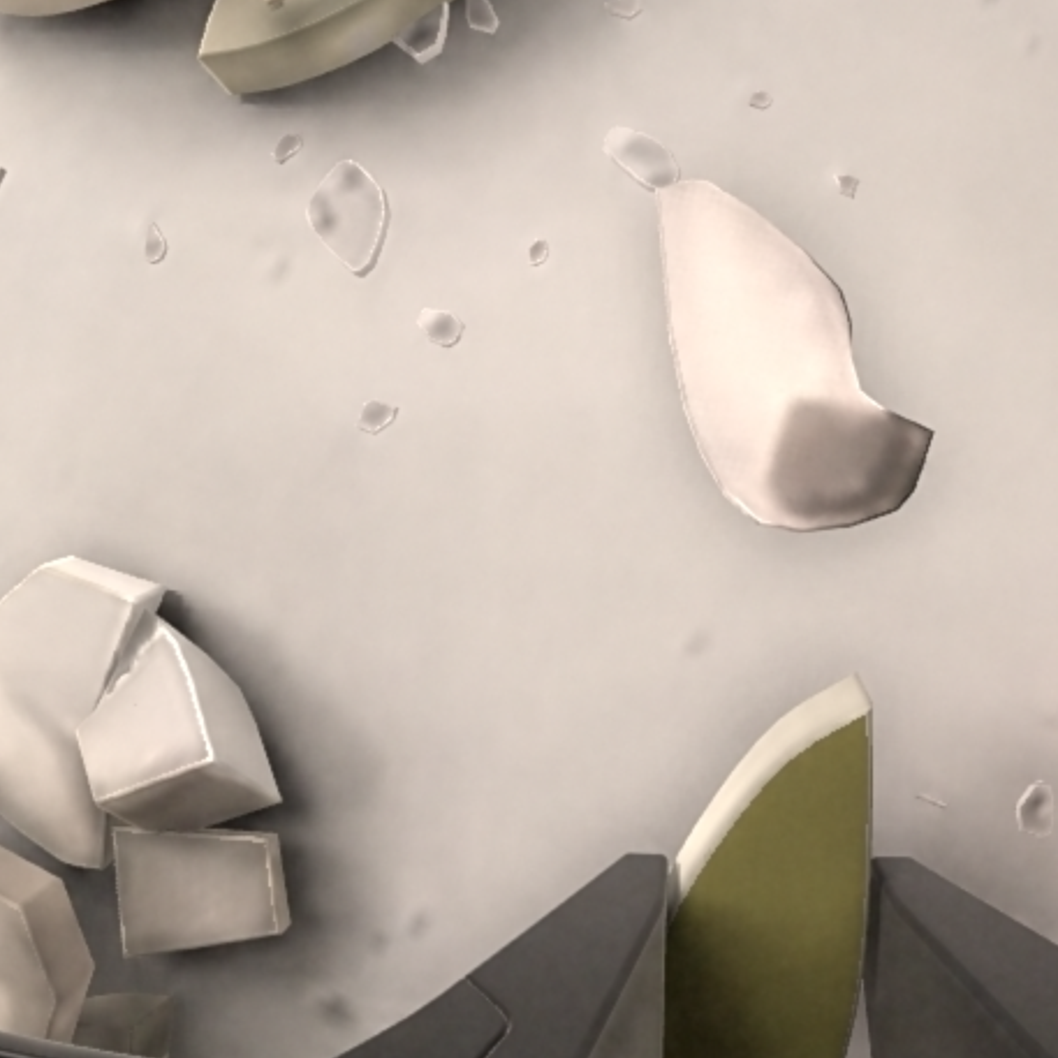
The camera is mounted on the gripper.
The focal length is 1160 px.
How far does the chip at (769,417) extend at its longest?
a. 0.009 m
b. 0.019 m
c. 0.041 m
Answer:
c
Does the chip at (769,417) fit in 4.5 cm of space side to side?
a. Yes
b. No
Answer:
a
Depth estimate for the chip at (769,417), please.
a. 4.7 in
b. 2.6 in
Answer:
a
